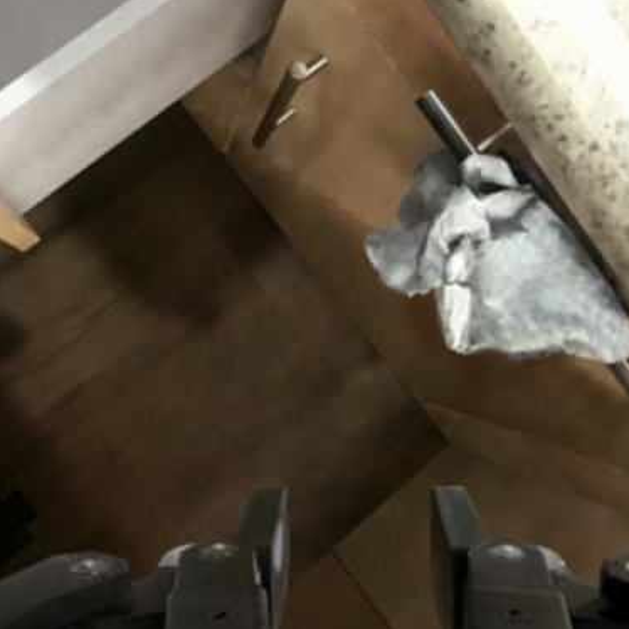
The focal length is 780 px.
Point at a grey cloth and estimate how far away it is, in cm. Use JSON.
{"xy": [508, 298], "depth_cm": 39.1}
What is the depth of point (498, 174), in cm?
35.8
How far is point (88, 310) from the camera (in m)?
1.083
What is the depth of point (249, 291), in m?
1.133
